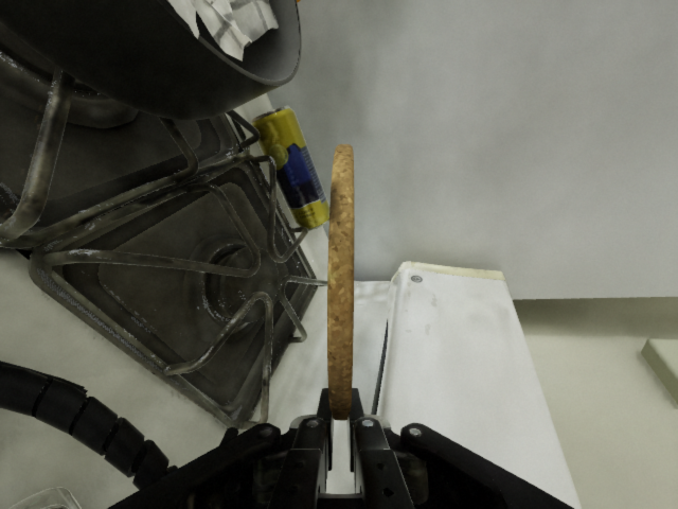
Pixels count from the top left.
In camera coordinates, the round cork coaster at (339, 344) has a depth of 9.3 centimeters.
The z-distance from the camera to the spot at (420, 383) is 25.1 centimeters.
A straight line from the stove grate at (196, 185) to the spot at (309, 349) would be 26.0 centimeters long.
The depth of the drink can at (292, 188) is 30.3 centimeters.
